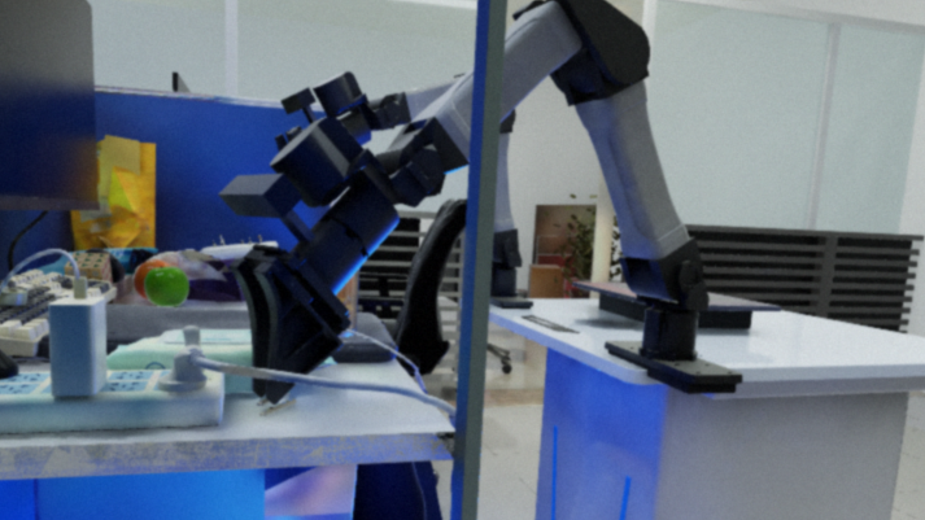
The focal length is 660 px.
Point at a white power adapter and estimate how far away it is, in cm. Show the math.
Position in the image: (78, 323)
Edges: (76, 299), (79, 395)
Apparent span = √((79 - 76)² + (395 - 299)²) = 96 px
Actual span ≈ 7.4 cm
Depth = focal length · actual span / apparent span = 660 · 7.4 / 96 = 50.9 cm
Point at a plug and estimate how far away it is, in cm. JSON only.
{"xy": [182, 381], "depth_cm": 53.2}
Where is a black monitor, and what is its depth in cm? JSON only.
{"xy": [17, 122], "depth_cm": 76.9}
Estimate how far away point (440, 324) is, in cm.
224.7
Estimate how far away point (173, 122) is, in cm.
157.3
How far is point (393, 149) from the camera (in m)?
0.620
